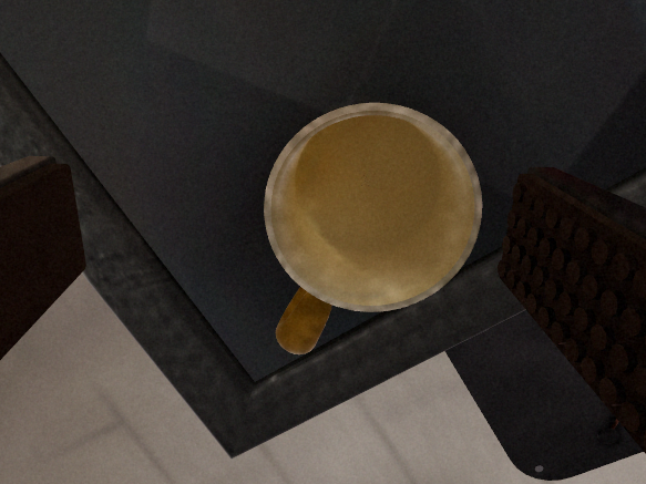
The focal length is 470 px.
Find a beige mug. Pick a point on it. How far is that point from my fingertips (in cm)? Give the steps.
Where the fingertips would meet: pixel (292, 198), depth: about 9.7 cm
Beige mug: pixel (367, 166), depth: about 27.0 cm
Forward = object depth - fingertip depth = 27.0 - 9.7 = 17.3 cm
Right of the fingertips: about 4.0 cm
Down from the fingertips: about -2.9 cm
Distance = sqrt(forward^2 + right^2 + down^2) = sqrt(17.3^2 + 4.0^2 + (-2.9)^2) = 18.0 cm
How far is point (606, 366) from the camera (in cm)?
5.8
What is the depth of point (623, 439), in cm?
70.3
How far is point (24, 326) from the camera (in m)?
0.068
